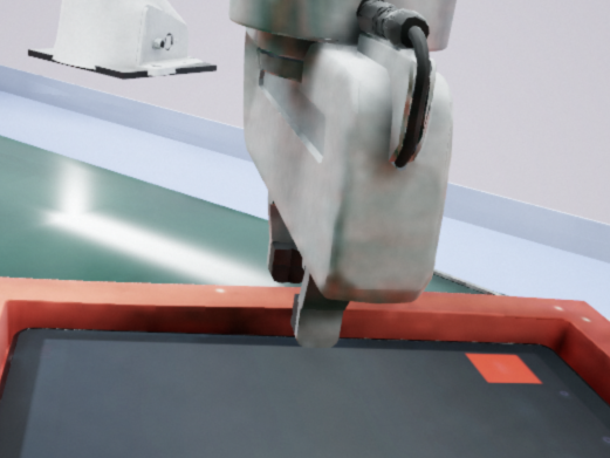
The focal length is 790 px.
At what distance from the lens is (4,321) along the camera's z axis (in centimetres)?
31.0

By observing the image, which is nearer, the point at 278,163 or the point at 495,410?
the point at 495,410

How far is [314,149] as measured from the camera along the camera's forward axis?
279 mm

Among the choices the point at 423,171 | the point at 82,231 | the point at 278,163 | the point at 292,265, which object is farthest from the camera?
the point at 82,231

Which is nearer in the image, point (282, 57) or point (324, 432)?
point (324, 432)

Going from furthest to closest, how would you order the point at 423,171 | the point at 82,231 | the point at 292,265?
1. the point at 82,231
2. the point at 292,265
3. the point at 423,171

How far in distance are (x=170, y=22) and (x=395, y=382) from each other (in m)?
0.872

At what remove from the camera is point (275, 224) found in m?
0.383

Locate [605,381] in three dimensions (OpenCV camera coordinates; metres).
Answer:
(0.131, 0.067, 0.345)

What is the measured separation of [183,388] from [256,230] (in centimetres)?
23.8

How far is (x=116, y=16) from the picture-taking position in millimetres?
1010

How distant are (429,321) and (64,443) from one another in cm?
17.6

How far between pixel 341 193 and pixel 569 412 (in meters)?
0.149

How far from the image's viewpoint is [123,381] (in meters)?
0.291

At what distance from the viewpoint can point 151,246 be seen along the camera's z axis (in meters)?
0.469

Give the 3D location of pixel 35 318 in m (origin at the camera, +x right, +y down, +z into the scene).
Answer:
(-0.111, 0.037, 0.323)

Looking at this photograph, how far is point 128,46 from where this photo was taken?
102.1 cm

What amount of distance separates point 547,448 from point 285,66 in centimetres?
17.2

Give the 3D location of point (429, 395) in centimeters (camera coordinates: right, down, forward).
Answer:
(4.9, 6.6, 31.4)

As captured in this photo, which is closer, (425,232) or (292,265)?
(425,232)

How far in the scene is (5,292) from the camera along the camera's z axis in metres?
0.323

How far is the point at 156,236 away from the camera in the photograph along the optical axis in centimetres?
48.6

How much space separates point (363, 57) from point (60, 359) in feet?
0.525
